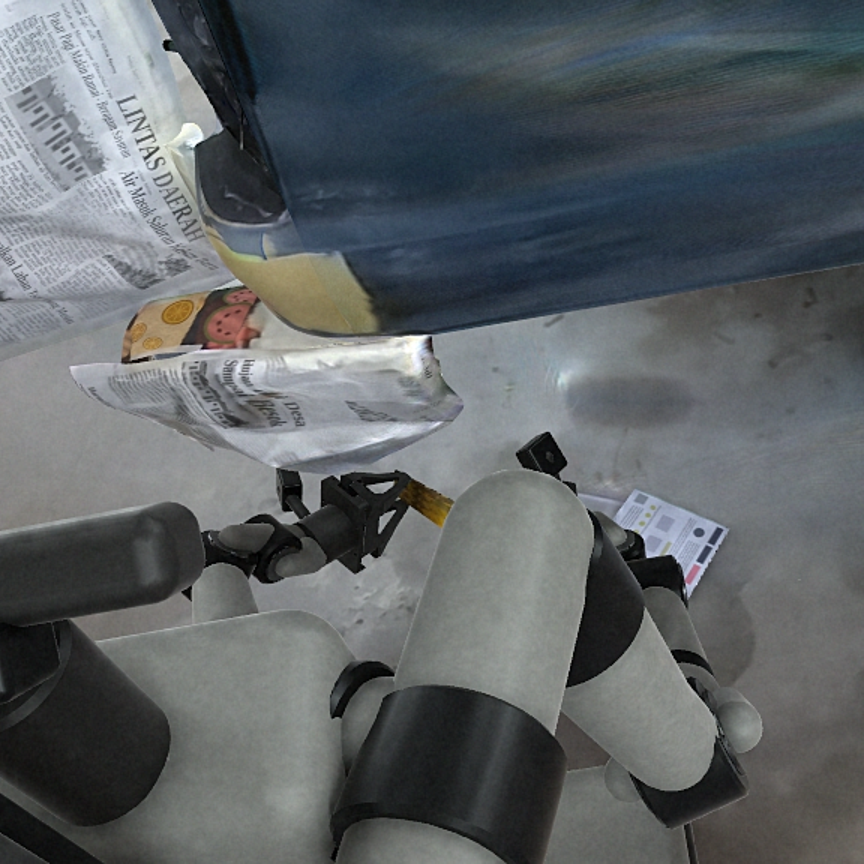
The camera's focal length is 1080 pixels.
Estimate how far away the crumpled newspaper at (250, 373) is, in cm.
89.2
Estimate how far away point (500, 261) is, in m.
0.768
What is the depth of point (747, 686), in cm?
123.9
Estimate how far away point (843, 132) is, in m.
0.708
